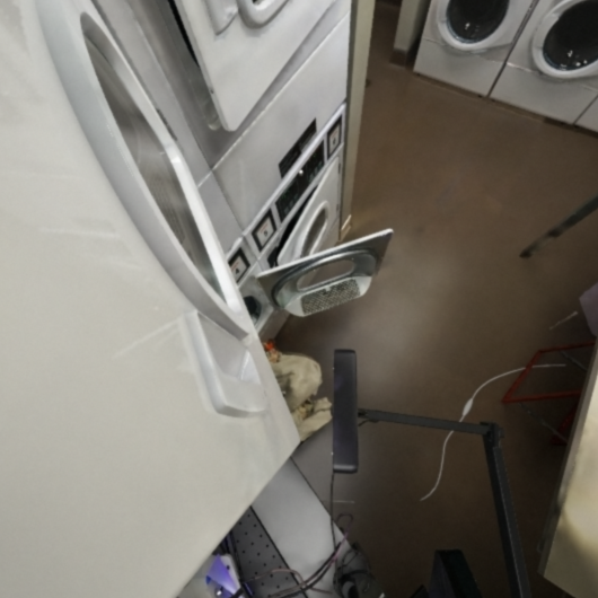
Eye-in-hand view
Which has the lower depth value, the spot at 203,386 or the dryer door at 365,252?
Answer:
The spot at 203,386
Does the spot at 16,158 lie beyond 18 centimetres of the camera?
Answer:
No
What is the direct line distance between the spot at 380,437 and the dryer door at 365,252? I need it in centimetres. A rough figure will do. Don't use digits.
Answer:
One hundred fourteen centimetres
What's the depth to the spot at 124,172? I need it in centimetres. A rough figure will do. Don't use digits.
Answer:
Seventeen centimetres
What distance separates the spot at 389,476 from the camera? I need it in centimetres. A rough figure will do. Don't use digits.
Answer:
One hundred sixty-five centimetres
